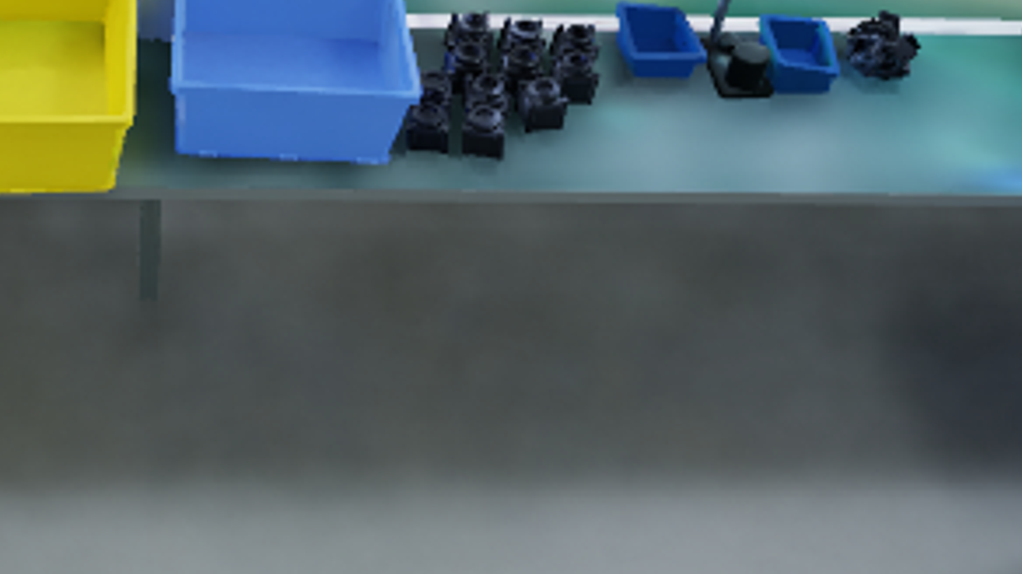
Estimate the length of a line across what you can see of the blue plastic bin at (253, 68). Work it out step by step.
Physical size ≈ 40.0 cm
Edge pixels: (172, 57), (416, 57)
Size in the image = 416 - 172 = 244 px
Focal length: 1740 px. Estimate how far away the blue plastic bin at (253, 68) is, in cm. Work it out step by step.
Distance from the camera = focal length × physical size / size in the image = 1740 × 40.0 / 244 = 285.2 cm
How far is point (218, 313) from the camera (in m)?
3.634
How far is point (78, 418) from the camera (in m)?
3.408
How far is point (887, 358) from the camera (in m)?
3.716
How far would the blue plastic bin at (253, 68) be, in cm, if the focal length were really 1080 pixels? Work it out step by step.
Distance from the camera = focal length × physical size / size in the image = 1080 × 40.0 / 244 = 177.0 cm
